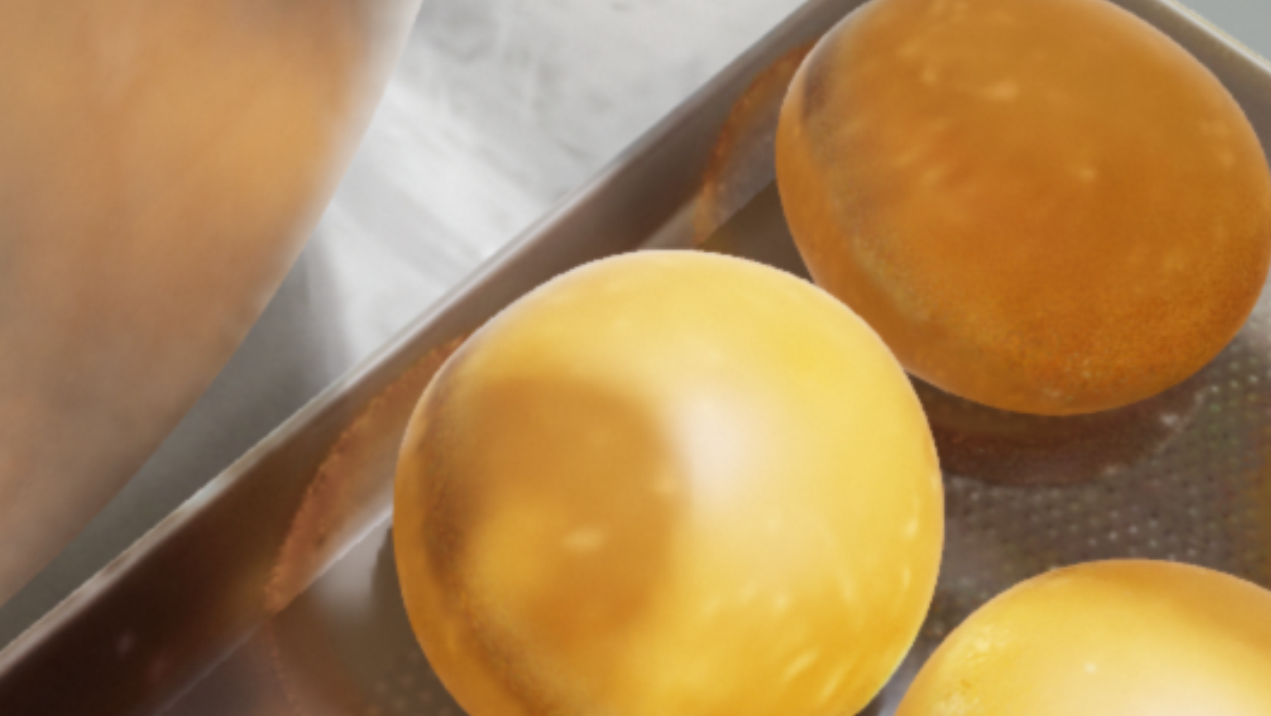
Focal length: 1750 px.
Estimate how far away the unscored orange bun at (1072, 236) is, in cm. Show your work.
Actual span ~ 10.1 cm
Edge pixels: (846, 16), (1204, 365)
Apparent span = sqrt((1204 - 846)**2 + (365 - 16)**2) = 500 px
Distance from the camera = focal length * actual span / apparent span = 1750 * 10.1 / 500 = 35.4 cm
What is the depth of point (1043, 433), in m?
0.372
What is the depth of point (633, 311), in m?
0.295
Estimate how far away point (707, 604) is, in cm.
27.5
